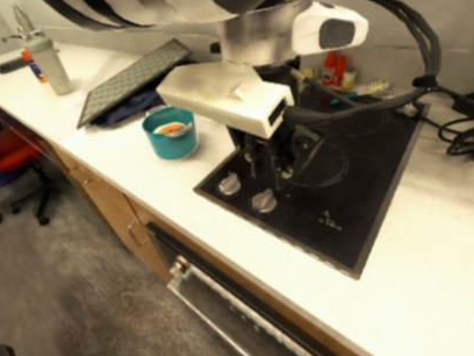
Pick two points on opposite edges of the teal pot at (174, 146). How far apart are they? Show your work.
Actual size ≈ 10.7 cm
Edge pixels: (146, 137), (196, 127)
Size in pixels = √((196 - 146)² + (137 - 127)²) = 51 px
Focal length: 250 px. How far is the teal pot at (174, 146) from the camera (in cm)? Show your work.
Distance from the camera = focal length · actual size / size in pixels = 250 · 10.7 / 51 = 52.5 cm
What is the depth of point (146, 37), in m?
1.15
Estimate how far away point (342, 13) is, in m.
0.21
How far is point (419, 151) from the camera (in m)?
0.47
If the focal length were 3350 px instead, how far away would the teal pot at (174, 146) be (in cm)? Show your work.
Distance from the camera = focal length · actual size / size in pixels = 3350 · 10.7 / 51 = 702.8 cm
